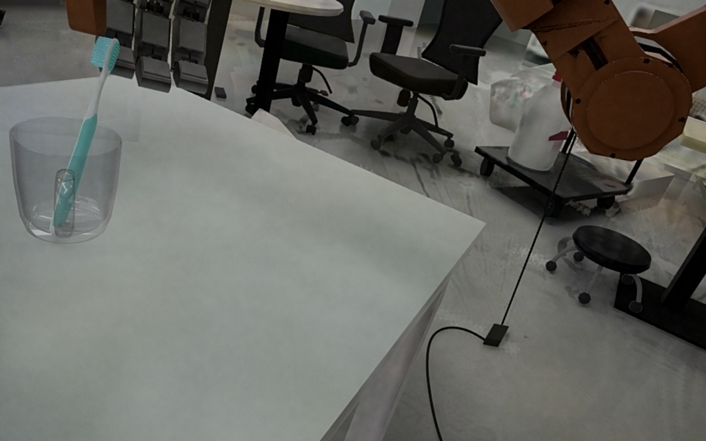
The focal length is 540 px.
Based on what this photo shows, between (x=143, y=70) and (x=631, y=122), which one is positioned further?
(x=143, y=70)

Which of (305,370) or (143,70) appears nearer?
(305,370)

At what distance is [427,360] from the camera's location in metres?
1.616

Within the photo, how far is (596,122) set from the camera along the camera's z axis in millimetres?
372

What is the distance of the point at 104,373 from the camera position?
0.347 m

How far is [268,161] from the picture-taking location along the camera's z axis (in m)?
0.705

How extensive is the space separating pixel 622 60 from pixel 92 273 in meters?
0.414

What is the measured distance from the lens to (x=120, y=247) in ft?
1.531

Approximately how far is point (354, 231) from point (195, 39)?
267mm

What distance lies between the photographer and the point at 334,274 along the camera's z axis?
0.513 m

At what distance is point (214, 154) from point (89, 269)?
0.282 meters

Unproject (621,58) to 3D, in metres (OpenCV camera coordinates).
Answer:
(0.174, -0.105, 0.352)

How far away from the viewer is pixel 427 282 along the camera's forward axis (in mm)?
544

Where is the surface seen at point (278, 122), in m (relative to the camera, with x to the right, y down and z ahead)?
(-0.212, -0.276, 1.536)

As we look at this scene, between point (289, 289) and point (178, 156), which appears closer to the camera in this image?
point (289, 289)

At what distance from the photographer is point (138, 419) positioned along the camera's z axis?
0.324 m

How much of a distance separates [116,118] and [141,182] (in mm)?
181
